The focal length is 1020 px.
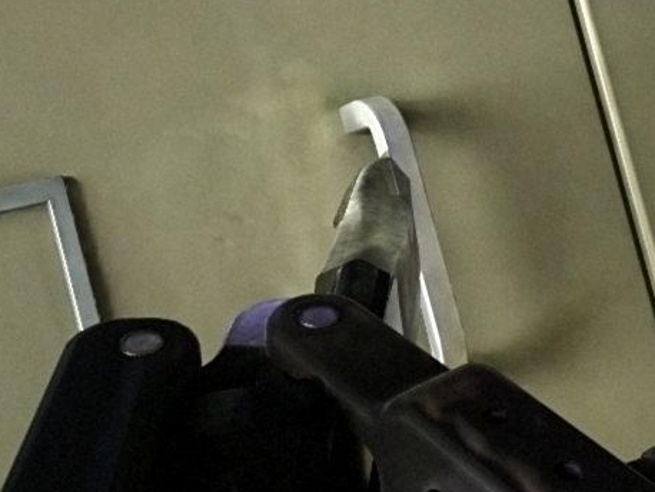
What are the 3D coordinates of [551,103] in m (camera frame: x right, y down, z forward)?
(0.079, -0.051, 0.356)

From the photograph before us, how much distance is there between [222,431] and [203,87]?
0.748ft

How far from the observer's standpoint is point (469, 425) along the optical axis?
0.301ft

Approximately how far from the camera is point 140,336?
114 millimetres

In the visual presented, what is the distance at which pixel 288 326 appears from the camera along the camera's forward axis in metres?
0.115

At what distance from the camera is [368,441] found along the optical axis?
10.3 cm

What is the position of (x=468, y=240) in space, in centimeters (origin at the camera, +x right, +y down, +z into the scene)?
(4.7, -0.2, 34.2)

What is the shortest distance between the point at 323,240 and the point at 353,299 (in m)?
0.204

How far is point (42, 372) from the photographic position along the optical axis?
30.1cm

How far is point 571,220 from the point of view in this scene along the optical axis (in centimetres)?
35.5

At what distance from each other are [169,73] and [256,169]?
0.128 ft

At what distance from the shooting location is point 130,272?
12.20 inches

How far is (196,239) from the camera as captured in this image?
0.316 metres

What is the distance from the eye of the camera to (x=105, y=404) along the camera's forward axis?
0.105 metres

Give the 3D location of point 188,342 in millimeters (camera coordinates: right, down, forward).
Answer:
(-15, 10, 114)
